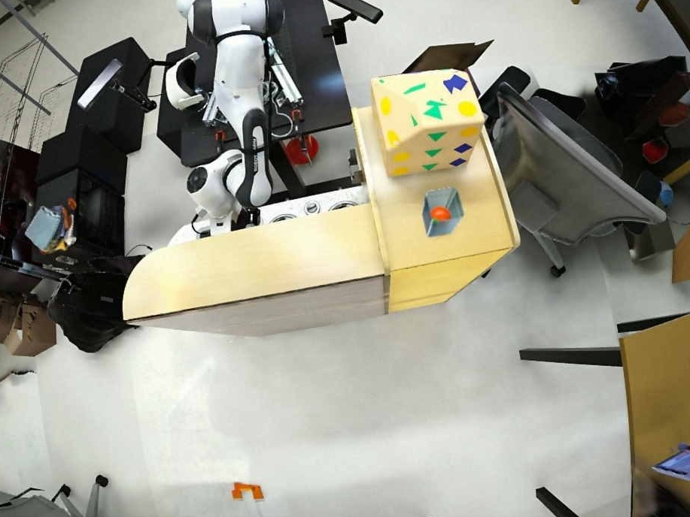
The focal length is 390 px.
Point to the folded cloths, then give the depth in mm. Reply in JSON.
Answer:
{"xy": [50, 224], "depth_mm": 1424}

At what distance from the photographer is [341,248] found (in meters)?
0.79

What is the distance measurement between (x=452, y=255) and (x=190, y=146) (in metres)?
0.96

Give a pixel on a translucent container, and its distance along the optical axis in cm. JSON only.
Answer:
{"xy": [454, 206], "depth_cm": 69.9}

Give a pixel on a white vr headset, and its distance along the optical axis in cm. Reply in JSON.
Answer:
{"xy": [174, 80], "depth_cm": 111.1}

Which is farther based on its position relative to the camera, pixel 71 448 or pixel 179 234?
pixel 71 448

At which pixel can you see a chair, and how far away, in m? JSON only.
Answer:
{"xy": [568, 190], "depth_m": 0.964}

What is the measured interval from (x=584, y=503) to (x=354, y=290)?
67.90 inches

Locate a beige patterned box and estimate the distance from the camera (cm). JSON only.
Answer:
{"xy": [433, 124], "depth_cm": 61.5}

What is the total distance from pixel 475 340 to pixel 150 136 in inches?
85.21

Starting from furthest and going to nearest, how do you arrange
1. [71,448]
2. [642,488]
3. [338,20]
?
[71,448] → [338,20] → [642,488]

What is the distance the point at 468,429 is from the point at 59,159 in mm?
2447

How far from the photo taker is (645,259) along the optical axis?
162.8 cm

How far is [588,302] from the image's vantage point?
5.333 feet

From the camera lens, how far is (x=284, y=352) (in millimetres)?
1736

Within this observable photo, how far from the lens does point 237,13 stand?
2.211 feet

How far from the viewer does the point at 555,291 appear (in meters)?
1.66

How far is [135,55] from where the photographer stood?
2006 millimetres

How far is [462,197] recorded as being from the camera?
0.77 m

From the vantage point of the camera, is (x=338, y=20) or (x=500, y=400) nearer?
(x=338, y=20)

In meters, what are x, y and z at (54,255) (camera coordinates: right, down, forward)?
(-1.433, -0.019, 1.536)

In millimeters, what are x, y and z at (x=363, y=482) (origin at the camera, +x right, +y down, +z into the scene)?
(82, 1026, 1562)
